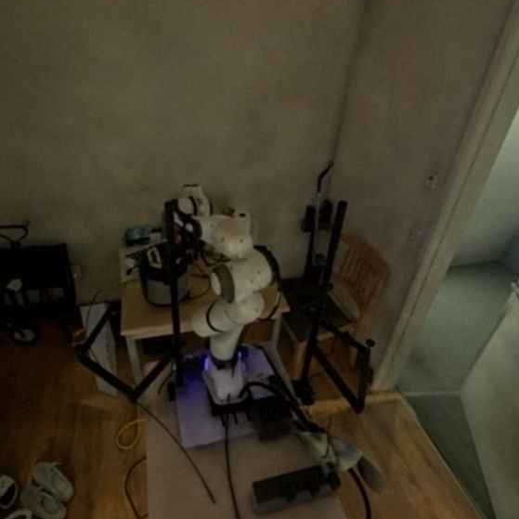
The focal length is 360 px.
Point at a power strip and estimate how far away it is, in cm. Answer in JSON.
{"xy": [309, 483], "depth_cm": 111.4}
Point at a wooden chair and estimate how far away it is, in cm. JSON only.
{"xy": [339, 315], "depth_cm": 233.2}
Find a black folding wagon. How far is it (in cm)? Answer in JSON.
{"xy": [23, 265], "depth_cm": 238.8}
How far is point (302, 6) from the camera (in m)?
2.060
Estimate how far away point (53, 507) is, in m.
1.775
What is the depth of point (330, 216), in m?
2.770
